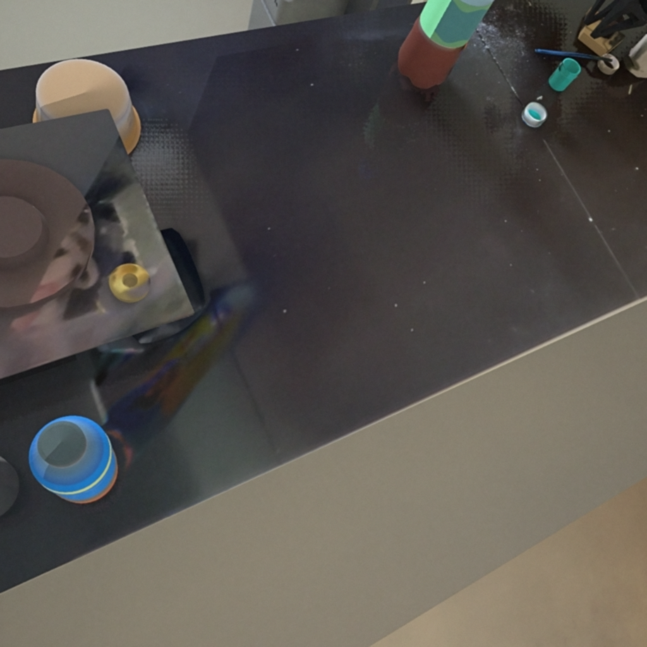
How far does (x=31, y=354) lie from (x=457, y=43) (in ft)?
2.299

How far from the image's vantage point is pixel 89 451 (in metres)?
0.501

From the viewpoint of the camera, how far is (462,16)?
2.717 feet

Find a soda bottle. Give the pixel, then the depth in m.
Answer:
(426,41), 0.882 m

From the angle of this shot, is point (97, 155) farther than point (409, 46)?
No

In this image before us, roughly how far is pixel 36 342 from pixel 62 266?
0.081 m

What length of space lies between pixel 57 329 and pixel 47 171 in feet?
0.581

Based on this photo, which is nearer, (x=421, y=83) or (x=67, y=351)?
(x=67, y=351)

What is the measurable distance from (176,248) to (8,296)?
210 millimetres

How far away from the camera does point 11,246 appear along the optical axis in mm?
611

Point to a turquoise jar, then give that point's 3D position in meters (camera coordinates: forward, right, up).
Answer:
[567, 76], at (1.008, 0.403, 0.409)

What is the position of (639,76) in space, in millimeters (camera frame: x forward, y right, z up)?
(1107, 573, 448)

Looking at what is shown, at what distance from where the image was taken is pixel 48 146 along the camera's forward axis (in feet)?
2.233

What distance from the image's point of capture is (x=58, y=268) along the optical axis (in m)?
0.625

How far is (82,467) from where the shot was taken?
1.635ft

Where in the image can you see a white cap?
(537, 117)

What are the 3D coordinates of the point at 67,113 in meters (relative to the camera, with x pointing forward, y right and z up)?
(0.721, -0.302, 0.248)

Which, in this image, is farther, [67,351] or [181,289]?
[181,289]

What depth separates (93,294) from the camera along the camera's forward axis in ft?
2.087

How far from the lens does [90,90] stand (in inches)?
29.11
